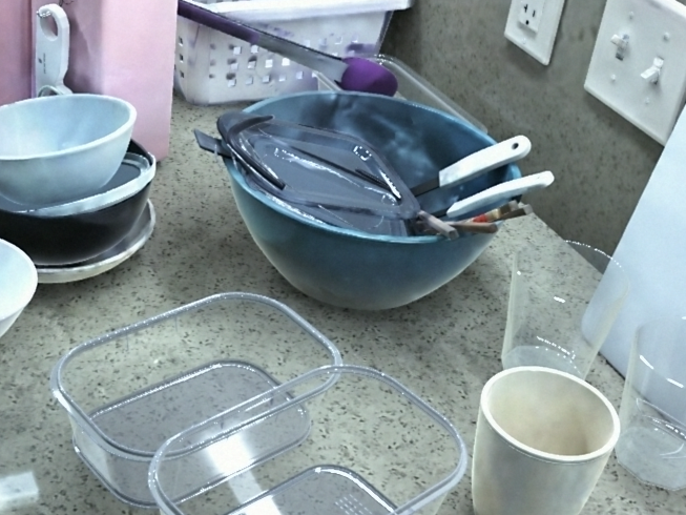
<question>How far do you reckon the clear plastic container at column 287, row 512 is from the blue bowl at column 297, row 253? In centimetres, please. Answer in a sentence.</question>
<answer>Between the clear plastic container at column 287, row 512 and the blue bowl at column 297, row 253, the distance is 22 centimetres.</answer>
<question>If you measured straight from the clear glass at column 579, row 293 to the point at column 561, row 446 with a ruler, what would you get? In centimetres, please. Answer in a sentence.</question>
<answer>The estimated distance from the point at column 561, row 446 to the clear glass at column 579, row 293 is 17 centimetres.</answer>
<question>Depth to the blue bowl at column 297, row 253, please. In centimetres, please. Answer in a sentence.</question>
<answer>The blue bowl at column 297, row 253 has a depth from the camera of 92 centimetres.</answer>
<question>Between the clear plastic container at column 287, row 512 and the clear glass at column 579, row 293, which is further from where the shot was taken? Answer in a sentence.</question>
<answer>Between the clear plastic container at column 287, row 512 and the clear glass at column 579, row 293, the one that lies farther from the camera is the clear glass.</answer>
<question>What's the z-distance of the point at column 333, row 341 from the camera? In centimetres, please. Answer in a sentence.</question>
<answer>The distance from the camera to the point at column 333, row 341 comes out to 95 centimetres.</answer>
<question>Let me know the depth of the point at column 671, row 172. In centimetres, please. Answer in a sentence.</question>
<answer>Looking through the camera, the point at column 671, row 172 is about 93 centimetres away.</answer>
<question>Give me the range from the camera to the point at column 561, row 446. In centimetres, please. Answer in a sentence.</question>
<answer>The point at column 561, row 446 sits 82 centimetres from the camera.</answer>
